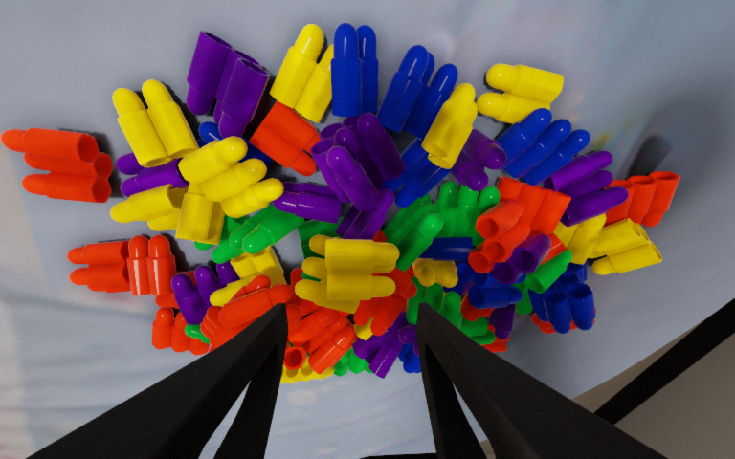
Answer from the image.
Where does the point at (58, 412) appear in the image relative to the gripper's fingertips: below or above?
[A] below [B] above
[A] below
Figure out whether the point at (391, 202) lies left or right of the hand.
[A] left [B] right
[B] right
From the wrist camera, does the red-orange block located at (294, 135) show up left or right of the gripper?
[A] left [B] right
[A] left
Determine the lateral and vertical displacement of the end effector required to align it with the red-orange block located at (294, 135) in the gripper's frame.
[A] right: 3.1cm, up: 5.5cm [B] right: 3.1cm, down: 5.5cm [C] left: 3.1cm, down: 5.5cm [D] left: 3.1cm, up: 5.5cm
[D] left: 3.1cm, up: 5.5cm
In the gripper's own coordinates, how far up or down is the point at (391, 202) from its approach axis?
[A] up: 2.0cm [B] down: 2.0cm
[A] up: 2.0cm
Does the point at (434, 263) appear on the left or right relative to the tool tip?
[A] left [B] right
[B] right
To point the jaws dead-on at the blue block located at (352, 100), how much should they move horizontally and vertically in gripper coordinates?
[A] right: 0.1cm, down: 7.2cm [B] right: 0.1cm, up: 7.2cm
[B] right: 0.1cm, up: 7.2cm
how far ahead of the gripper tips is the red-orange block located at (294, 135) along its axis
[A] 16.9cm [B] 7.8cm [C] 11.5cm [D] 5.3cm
[B] 7.8cm
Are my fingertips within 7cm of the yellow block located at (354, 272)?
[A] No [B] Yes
[B] Yes
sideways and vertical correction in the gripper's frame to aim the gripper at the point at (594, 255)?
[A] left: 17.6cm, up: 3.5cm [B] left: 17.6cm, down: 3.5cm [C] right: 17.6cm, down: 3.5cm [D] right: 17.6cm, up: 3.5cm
[C] right: 17.6cm, down: 3.5cm
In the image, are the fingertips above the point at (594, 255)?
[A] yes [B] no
[B] no
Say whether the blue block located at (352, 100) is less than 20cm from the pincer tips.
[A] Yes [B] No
[A] Yes
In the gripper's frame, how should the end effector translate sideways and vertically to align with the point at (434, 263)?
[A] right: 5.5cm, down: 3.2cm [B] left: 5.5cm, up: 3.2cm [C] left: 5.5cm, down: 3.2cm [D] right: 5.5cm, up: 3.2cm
[A] right: 5.5cm, down: 3.2cm
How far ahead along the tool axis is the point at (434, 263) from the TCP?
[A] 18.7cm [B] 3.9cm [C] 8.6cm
[C] 8.6cm
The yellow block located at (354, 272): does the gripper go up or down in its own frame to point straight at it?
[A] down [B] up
[A] down
